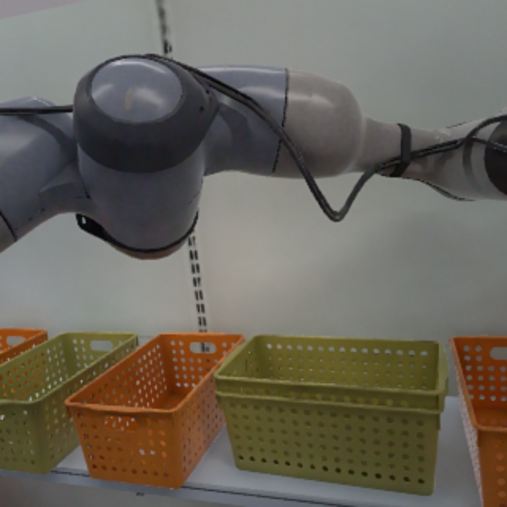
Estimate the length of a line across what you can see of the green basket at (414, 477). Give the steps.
Real span ≈ 25.9 cm
Opposite edges: (231, 449), (438, 436)
Apparent span = √((438 - 231)² + (449 - 436)²) = 207 px
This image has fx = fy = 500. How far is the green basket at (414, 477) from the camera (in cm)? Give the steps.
Depth = focal length × real span / apparent span = 500 × 25.9 / 207 = 62.6 cm
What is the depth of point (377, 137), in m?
0.593
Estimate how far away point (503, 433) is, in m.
0.506
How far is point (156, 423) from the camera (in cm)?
61.6
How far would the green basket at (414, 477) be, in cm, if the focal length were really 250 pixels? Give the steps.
Depth = focal length × real span / apparent span = 250 × 25.9 / 207 = 31.3 cm
